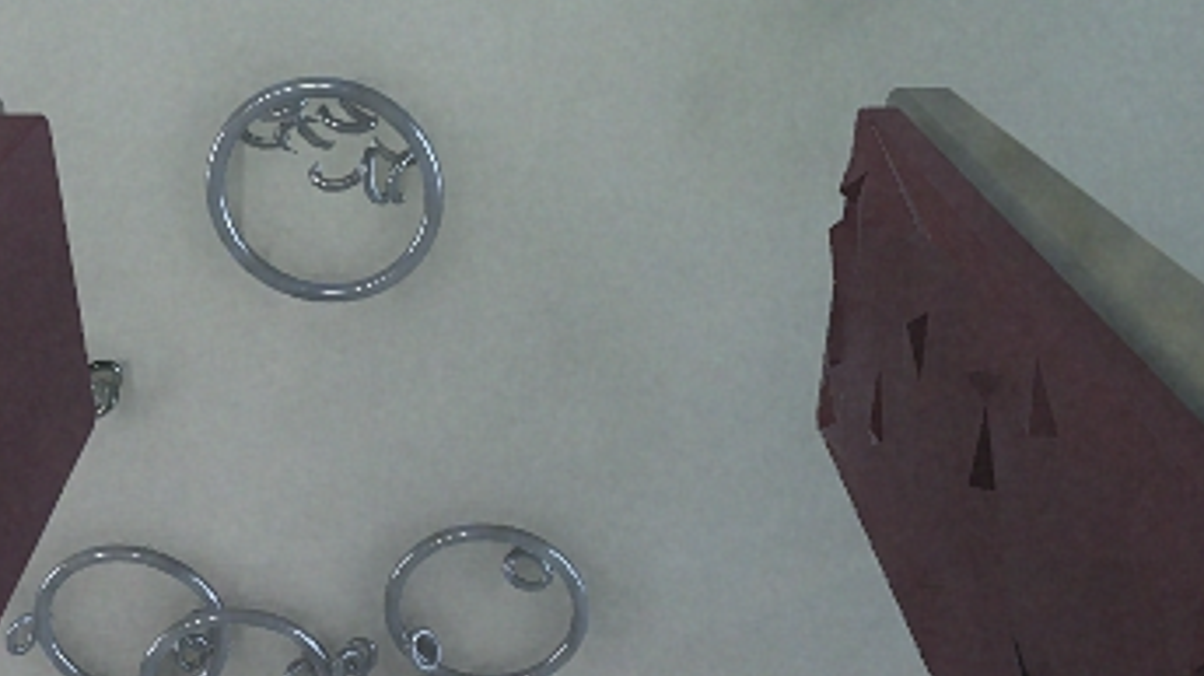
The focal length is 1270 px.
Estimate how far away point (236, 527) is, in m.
0.160
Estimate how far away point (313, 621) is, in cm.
16.6
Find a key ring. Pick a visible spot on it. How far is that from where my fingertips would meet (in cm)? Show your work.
Where the fingertips would meet: pixel (443, 272), depth ≈ 7.8 cm
Key ring: pixel (425, 236), depth ≈ 13.9 cm
Ahead = object depth − fingertip depth = 13.9 − 7.8 = 6.1 cm
Right of the fingertips ≈ -0.2 cm
Down from the fingertips ≈ -0.5 cm
Straight-line distance = √(ahead² + right² + down²) = √(6.1² + (-0.2)² + (-0.5)²) = 6.1 cm
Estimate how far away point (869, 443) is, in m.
0.070
